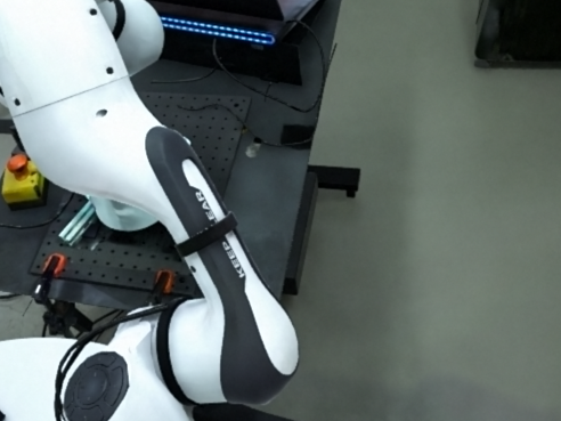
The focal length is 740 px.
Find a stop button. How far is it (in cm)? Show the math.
Pixel: (26, 195)
Edges: (3, 183), (49, 183)
Size in pixels = 49 - 3 = 46 px
Real size ≈ 8.6 cm
Distance = focal length · real size / size in pixels = 740 · 8.6 / 46 = 138.3 cm
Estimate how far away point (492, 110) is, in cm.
233.2
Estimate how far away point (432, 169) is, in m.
2.240
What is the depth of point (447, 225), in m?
2.111
